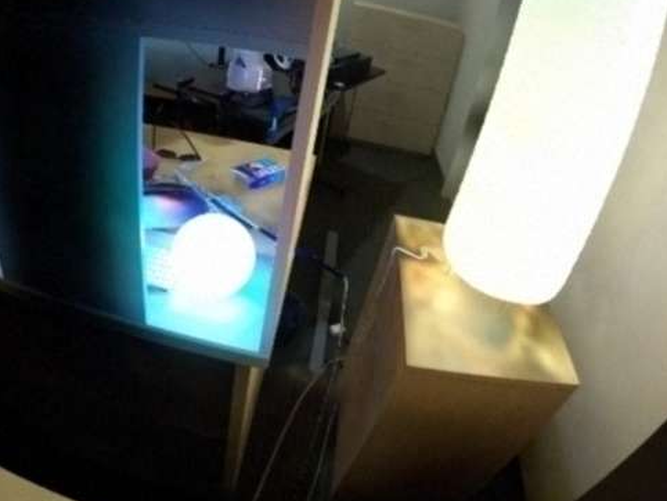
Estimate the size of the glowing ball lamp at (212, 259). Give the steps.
Actual size: about 14.1 cm
Edges: (212, 213), (212, 298)
Apparent size = 298 - 213 = 85 px
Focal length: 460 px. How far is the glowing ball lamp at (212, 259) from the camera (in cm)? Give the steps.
Distance = focal length * actual size / apparent size = 460 * 14.1 / 85 = 76.3 cm
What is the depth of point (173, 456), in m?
1.207
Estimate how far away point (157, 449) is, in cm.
121.6
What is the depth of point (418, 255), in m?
1.086
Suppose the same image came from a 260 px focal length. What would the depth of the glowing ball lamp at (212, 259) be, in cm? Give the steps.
Distance = focal length * actual size / apparent size = 260 * 14.1 / 85 = 43.1 cm
